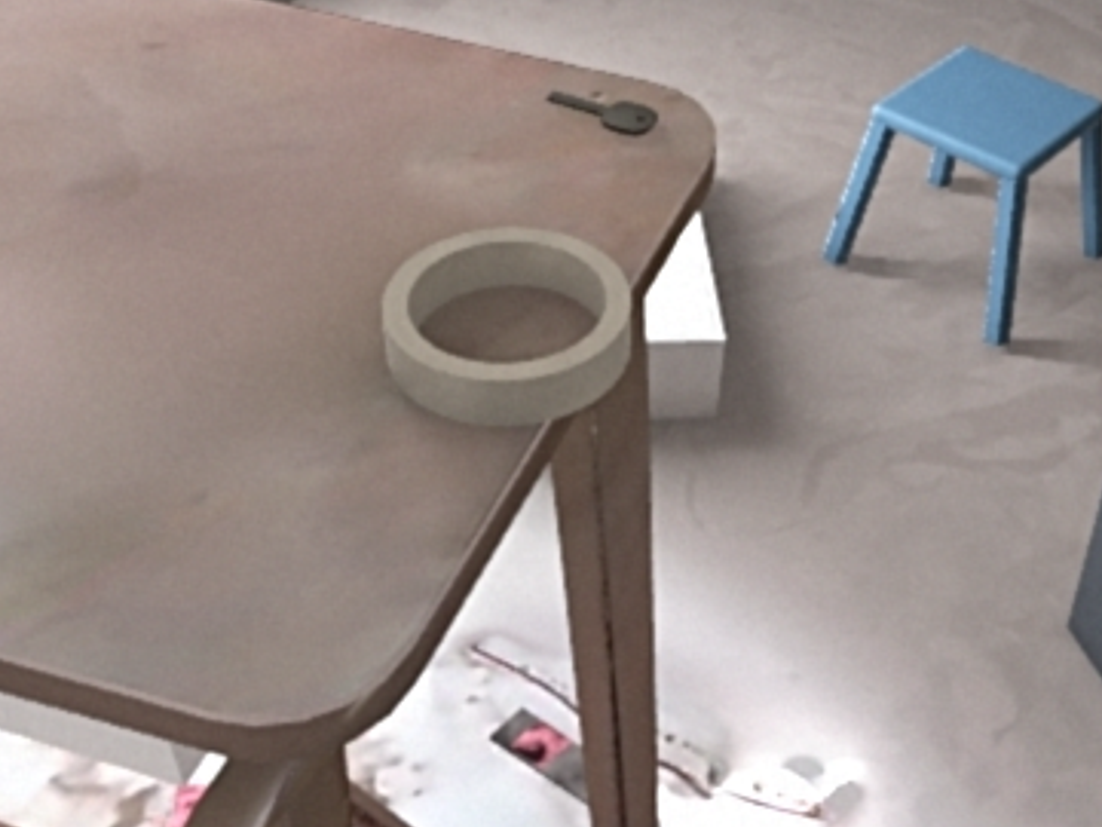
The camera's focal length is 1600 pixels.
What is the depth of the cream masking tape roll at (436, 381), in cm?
58.1
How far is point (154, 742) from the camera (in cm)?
51.1
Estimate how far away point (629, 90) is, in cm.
76.2
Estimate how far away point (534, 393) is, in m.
0.568
